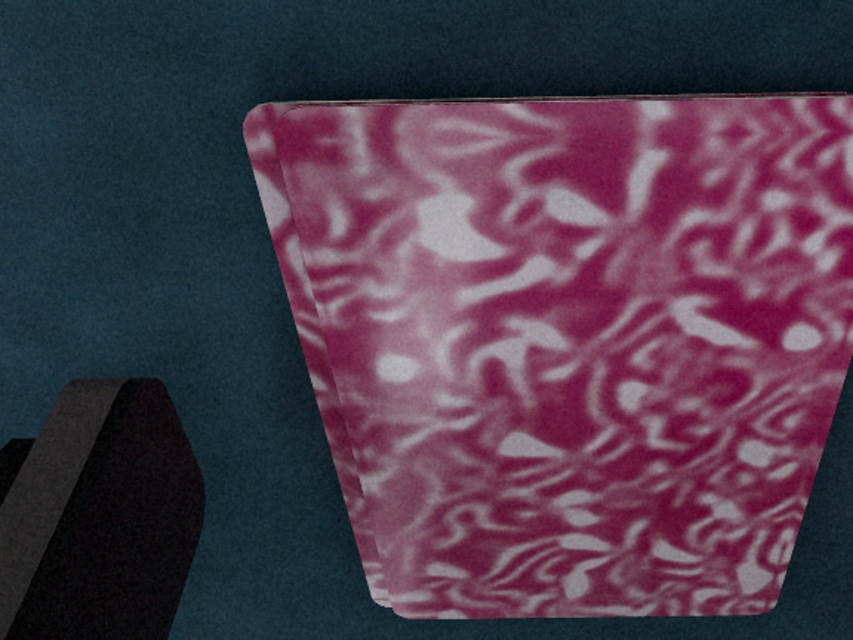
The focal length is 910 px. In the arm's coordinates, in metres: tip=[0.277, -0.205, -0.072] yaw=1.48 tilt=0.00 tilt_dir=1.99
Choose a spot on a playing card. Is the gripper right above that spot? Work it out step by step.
Playing card: at (600, 420)
Where the gripper would land: (609, 351)
Gap right in the image ~ -0.001 m
Gap up in the image ~ -0.011 m
Image right, in the arm's axes = (cos(yaw), sin(yaw)) = (cos(1.48), sin(1.48)) = (0.091, 0.996)
Image up, in the arm's axes = (-sin(yaw), cos(yaw)) = (-0.996, 0.091)
Move = gap right * image right + gap up * image up = -0.001 * (0.091, 0.996) + (-0.011) * (-0.996, 0.091) = (0.011, -0.002) m
Target = tip + move = (0.277, -0.205) + (0.011, -0.002) = (0.288, -0.207) m
Length of the move = sqrt(0.011**2 + (-0.002)**2) = 0.011 m
Lined up (within 0.02 m)? 0.011 < 0.02, so yes
